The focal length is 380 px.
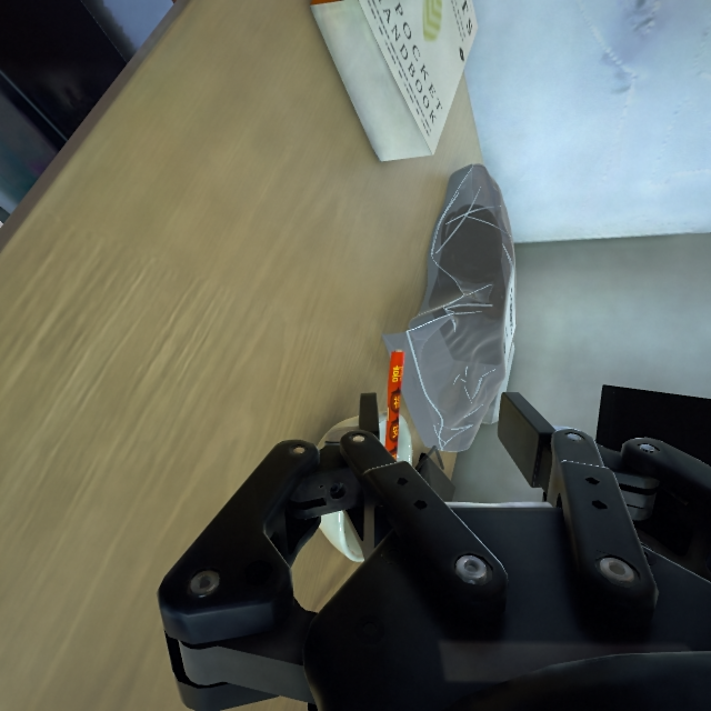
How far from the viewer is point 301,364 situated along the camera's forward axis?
1.080 ft

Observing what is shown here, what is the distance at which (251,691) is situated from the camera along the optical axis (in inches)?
2.90

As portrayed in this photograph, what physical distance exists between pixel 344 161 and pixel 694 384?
72.4 centimetres

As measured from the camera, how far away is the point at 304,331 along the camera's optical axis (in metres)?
0.328

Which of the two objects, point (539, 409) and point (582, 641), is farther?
point (539, 409)

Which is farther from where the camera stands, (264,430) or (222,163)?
(264,430)

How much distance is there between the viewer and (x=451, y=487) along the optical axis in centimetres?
71.0

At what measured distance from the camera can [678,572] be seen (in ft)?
0.245

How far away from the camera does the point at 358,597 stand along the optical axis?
71 mm

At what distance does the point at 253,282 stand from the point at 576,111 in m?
0.614

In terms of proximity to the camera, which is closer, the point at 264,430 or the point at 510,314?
the point at 264,430

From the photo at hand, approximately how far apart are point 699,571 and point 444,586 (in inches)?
3.10

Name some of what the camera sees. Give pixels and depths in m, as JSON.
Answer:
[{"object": "plastic bag", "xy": [474, 364], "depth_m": 0.507}]

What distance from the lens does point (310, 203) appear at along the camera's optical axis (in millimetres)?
317

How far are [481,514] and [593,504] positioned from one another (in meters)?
0.024

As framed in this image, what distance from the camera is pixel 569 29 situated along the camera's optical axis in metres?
0.506

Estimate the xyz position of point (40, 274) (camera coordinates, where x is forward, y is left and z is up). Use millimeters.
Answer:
(171, 141, 36)

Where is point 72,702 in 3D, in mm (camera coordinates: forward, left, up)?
(201, 148, -182)
